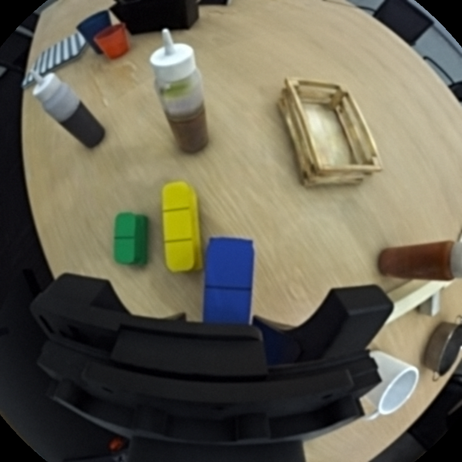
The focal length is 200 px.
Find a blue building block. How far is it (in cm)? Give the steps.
Pixel: (239, 255)
Endpoints: (204, 279), (252, 282)
Apparent size = √((252 − 204)² + (282 − 279)²) = 48 px
Physical size ≈ 2.8 cm
Distance = focal length × physical size / apparent size = 200 × 2.8 / 48 = 11.7 cm
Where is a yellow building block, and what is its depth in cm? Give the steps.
Pixel: (178, 218)
Endpoints: (177, 182), (185, 270)
Apparent size = √((185 − 177)² + (270 − 182)²) = 88 px
Physical size ≈ 9.2 cm
Distance = focal length × physical size / apparent size = 200 × 9.2 / 88 = 20.9 cm
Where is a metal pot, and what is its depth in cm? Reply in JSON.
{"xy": [440, 328], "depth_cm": 22.7}
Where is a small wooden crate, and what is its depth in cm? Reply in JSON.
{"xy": [325, 133], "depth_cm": 27.9}
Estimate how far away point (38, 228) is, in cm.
25.1
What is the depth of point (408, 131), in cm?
29.8
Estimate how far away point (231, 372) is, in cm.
2.9
